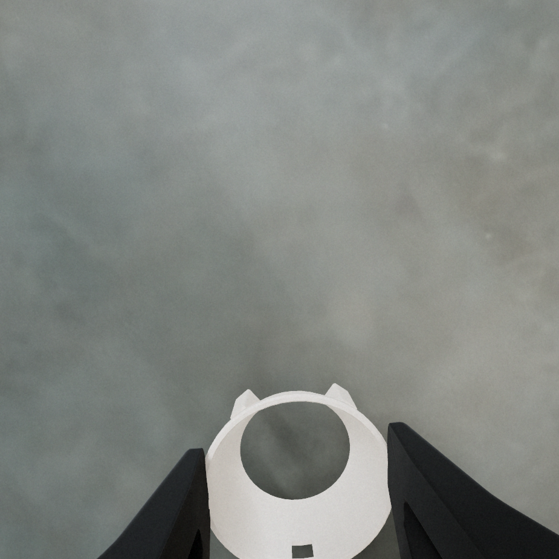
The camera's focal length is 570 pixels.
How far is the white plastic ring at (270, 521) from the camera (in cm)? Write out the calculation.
Actual span ≈ 3.6 cm
Opposite edges: (207, 486), (387, 474)
Span in the image = √((387 − 207)² + (486 − 474)²) = 180 px
Distance = focal length × actual span ÷ span in the image = 570 × 3.6 ÷ 180 = 11.4 cm
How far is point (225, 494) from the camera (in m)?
0.120
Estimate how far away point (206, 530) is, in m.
0.106
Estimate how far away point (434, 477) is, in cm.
8.4
